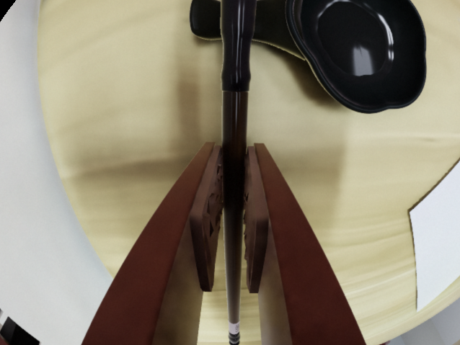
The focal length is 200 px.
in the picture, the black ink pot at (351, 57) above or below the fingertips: above
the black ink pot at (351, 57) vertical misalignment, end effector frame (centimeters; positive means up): +4.8
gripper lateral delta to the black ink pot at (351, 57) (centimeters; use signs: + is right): +5.1
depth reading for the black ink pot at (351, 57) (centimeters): 6.8
